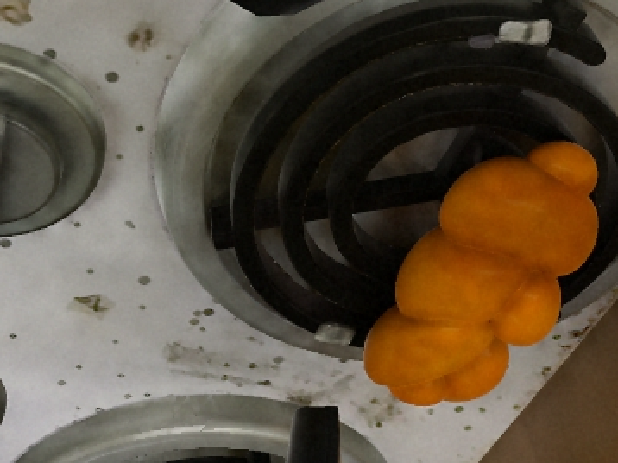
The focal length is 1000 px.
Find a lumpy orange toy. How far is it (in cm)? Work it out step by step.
Location: (506, 287)
Endpoints: (420, 238), (558, 307)
Apparent span = sqrt((558 - 420)**2 + (307 - 238)**2) = 154 px
Physical span ~ 3.5 cm
Distance = focal length * physical span / apparent span = 1000 * 3.5 / 154 = 22.7 cm
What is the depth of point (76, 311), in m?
0.267
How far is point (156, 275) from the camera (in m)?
0.263
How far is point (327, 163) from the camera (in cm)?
23.7
